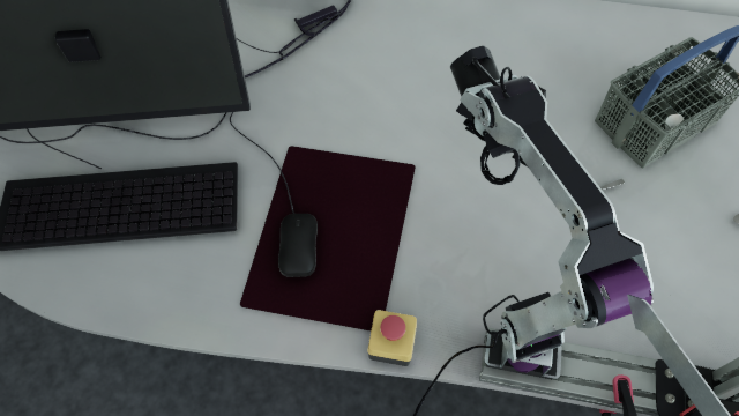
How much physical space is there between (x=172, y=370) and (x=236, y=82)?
3.185 ft

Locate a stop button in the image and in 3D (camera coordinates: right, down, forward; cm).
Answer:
(385, 344), at (2.5, 21.9, 98.7)

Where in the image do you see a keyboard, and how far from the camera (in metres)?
[43,221], 1.155 metres

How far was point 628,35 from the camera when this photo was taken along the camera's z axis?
4.550 ft

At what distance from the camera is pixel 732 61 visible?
1344 millimetres

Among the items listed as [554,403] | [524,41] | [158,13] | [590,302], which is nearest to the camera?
[590,302]

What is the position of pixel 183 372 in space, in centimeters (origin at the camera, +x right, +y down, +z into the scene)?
(-53.5, 47.2, 177.1)

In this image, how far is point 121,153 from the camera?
1.25 meters

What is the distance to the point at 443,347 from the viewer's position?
3.423ft

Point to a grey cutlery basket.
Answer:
(648, 96)

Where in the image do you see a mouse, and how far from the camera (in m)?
[304, 238], 1.100 m

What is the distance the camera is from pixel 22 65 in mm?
1121

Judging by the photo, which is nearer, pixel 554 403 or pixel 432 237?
pixel 432 237

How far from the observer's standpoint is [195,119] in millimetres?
1288

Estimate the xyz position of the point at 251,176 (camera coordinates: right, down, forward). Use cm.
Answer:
(-23.3, -6.3, 121.7)

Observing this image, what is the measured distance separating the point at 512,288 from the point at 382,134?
15.96 inches

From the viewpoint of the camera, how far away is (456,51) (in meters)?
1.37

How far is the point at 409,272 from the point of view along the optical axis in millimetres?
1112

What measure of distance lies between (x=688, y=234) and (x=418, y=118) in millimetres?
559

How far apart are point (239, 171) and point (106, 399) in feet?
3.06

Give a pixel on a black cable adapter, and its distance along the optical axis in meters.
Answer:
(327, 13), 1.412 meters

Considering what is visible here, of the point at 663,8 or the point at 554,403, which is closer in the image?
the point at 663,8
